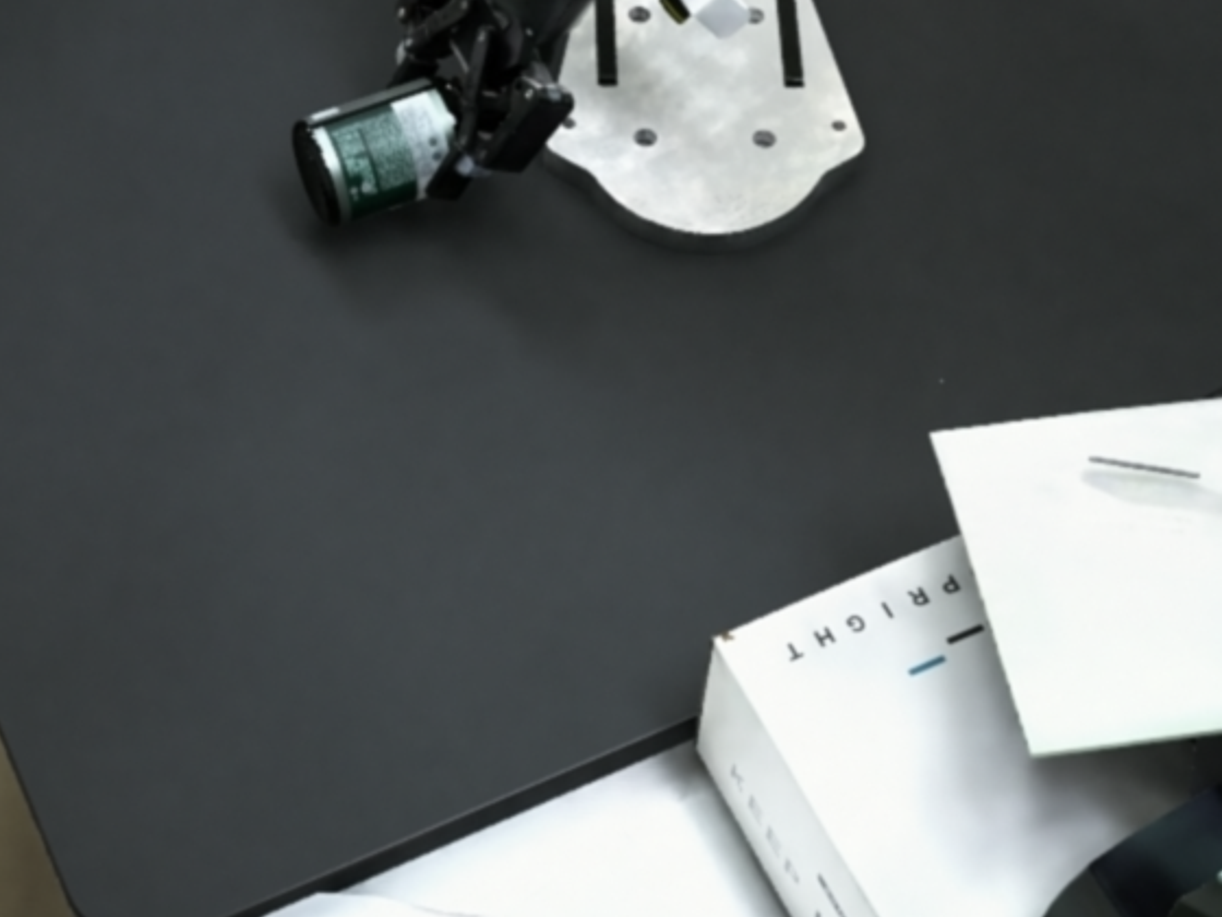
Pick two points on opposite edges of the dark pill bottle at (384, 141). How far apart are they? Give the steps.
Actual size ≈ 6.4 cm
Edge pixels: (369, 96), (405, 204)
Size in pixels = √((405 - 369)² + (204 - 96)²) = 114 px
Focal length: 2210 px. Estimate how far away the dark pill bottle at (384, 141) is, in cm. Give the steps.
Depth = focal length × actual size / size in pixels = 2210 × 6.4 / 114 = 124.1 cm
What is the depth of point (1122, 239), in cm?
129.1
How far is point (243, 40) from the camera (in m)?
1.369
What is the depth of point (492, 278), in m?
1.272
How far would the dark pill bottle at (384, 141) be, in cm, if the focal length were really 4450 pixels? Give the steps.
Depth = focal length × actual size / size in pixels = 4450 × 6.4 / 114 = 249.8 cm
